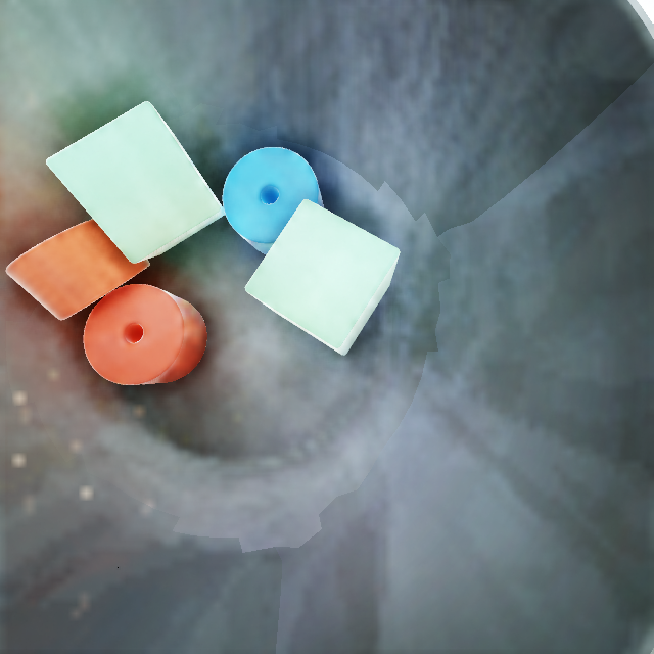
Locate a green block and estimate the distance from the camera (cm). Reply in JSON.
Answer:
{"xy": [346, 279], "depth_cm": 8.1}

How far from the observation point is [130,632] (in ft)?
0.222

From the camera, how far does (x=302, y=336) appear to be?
113mm

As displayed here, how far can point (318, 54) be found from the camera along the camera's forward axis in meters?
0.089

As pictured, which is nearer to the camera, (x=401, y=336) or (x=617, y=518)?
(x=617, y=518)

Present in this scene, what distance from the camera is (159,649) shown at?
65 mm

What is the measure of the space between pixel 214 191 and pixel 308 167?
0.151 ft

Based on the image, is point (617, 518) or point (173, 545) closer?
point (617, 518)

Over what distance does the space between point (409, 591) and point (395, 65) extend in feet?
0.408

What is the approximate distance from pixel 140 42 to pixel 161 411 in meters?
0.116

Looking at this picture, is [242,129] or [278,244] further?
[242,129]

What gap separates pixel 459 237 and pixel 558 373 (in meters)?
0.047

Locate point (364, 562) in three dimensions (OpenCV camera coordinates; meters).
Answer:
(0.009, 0.056, 0.072)

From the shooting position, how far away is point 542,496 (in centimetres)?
5.4

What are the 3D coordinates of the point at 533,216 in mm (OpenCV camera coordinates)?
(47, -25, 68)

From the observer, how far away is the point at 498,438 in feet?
0.223

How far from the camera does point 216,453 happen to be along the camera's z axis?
0.108 m

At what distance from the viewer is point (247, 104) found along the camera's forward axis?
105 mm
